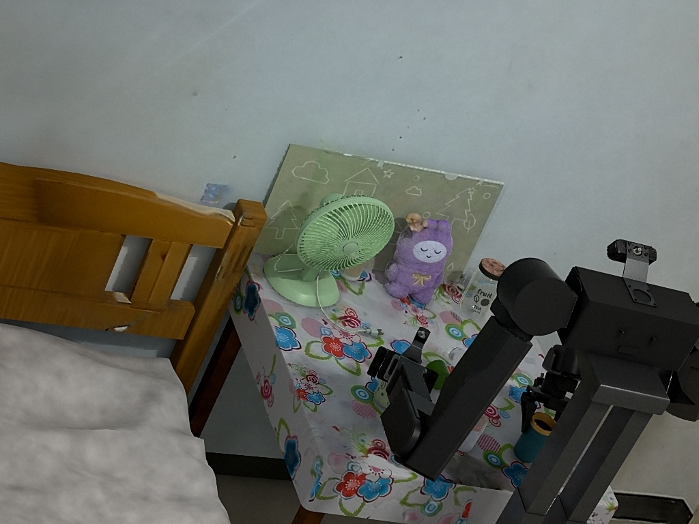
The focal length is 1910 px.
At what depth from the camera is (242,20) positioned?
4124 millimetres

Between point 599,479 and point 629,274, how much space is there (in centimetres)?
40.8

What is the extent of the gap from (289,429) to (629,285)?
879 millimetres

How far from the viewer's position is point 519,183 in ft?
15.262

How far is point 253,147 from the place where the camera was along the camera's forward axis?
434.9 cm

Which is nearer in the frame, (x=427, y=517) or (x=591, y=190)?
(x=427, y=517)

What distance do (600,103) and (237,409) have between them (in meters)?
1.201

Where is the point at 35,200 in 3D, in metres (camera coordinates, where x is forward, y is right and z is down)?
(4.179, -0.686, -0.135)

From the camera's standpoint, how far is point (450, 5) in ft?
13.965

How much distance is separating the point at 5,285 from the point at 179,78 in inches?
24.58

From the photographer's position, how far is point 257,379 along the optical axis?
4.325 meters

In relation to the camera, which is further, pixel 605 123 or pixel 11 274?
pixel 605 123

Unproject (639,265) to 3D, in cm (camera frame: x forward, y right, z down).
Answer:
(370.7, 56.2, 0.7)

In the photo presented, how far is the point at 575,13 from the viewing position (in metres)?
4.373

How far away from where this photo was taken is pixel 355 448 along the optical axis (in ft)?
13.299

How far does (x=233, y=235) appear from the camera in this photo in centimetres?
439.1
